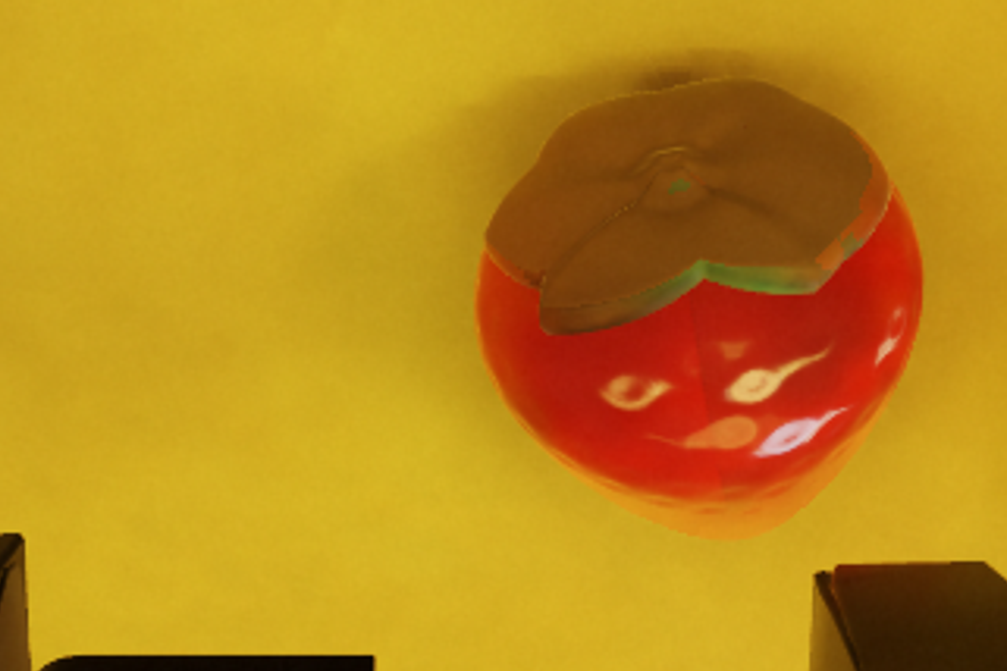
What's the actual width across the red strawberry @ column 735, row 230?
about 3.9 cm
